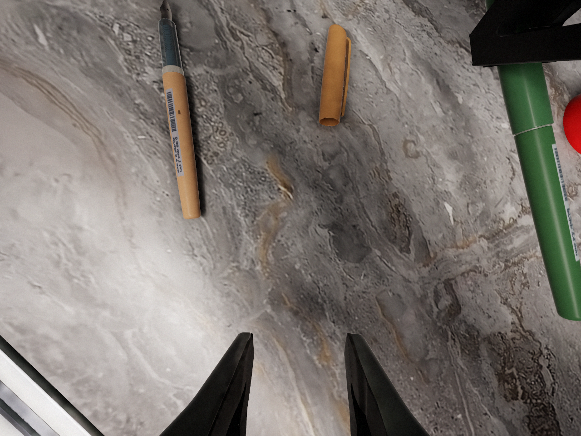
Give me the depth of the light orange pen at x=180, y=158. (in millimeters) 139
distance from camera to the green pen at x=567, y=286? (in millimeters) 104
Between the orange pen cap at x=334, y=55 and the light orange pen at x=180, y=158, how far is it? (in millimeters) 108
How far is pixel x=563, y=282 from me, looking through this camera? (in millimeters) 104
Camera-to-orange pen cap at x=334, y=55 range? (in millimeters) 154
does pixel x=400, y=178 sit further than 90 mm away from the lens Yes.
